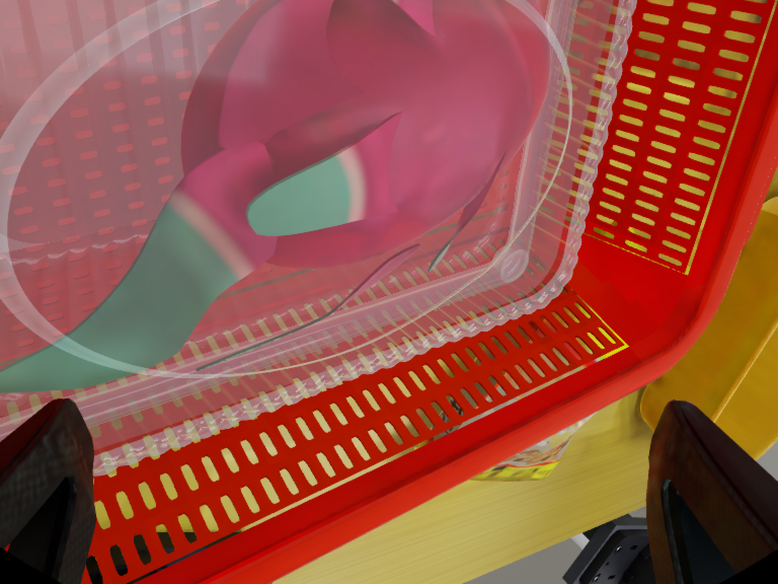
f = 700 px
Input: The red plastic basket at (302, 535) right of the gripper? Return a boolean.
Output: False
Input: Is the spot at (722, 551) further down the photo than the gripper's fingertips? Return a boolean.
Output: True
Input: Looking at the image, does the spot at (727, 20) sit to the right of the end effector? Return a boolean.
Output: True
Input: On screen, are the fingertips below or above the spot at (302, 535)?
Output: Above
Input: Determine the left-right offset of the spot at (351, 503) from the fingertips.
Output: Left 0.009 meters
